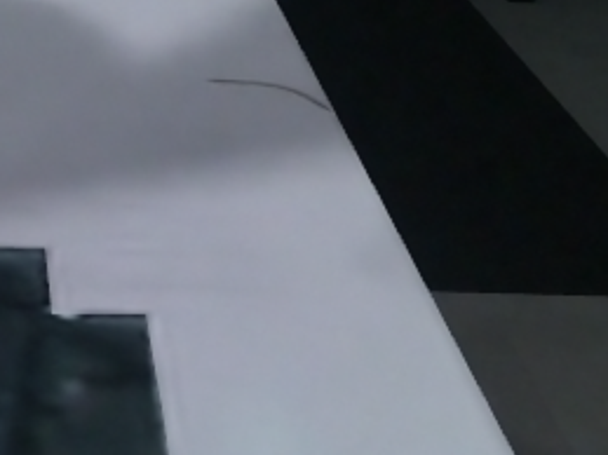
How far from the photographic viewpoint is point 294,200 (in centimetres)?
29.3

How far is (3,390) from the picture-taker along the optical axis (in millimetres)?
202

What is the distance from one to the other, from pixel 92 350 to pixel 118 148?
0.332 ft

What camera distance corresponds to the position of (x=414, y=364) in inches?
9.36

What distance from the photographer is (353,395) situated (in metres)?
0.224

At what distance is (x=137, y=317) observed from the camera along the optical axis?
0.232 metres

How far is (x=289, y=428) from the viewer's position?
0.692 ft

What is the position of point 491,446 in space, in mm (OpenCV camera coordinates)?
(41, 50, 219)

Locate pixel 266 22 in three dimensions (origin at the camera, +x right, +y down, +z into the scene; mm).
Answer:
(-18, -89, 411)

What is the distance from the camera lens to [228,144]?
31.6 cm

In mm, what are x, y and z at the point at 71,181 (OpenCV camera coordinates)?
(-73, -15, 281)

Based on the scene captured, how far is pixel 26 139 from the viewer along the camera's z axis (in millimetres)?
298

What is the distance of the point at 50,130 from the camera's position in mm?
305
